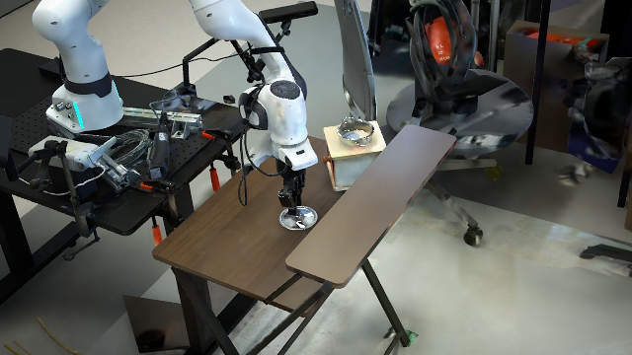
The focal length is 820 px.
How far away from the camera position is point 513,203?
10.637 feet

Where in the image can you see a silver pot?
[354,139]

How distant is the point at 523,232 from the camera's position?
10.164ft

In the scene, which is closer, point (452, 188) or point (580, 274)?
point (580, 274)

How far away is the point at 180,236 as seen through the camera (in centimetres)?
206.3

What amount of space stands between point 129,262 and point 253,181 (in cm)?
105.1

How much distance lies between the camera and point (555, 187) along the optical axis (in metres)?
3.309

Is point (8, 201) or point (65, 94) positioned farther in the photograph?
point (8, 201)

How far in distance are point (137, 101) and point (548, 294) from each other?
1521 millimetres

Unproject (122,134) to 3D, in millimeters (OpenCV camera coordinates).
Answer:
(-533, -119, 2266)

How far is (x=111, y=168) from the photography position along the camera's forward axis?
2137mm

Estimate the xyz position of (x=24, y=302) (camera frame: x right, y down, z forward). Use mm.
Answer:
(-1049, 449, 2949)

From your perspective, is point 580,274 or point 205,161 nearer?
point 205,161

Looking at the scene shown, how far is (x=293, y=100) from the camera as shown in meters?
1.857

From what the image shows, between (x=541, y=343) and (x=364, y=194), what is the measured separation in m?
1.049

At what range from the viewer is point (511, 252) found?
3008 mm

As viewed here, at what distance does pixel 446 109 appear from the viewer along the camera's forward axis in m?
2.931

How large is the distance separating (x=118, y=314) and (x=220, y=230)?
3.204 feet
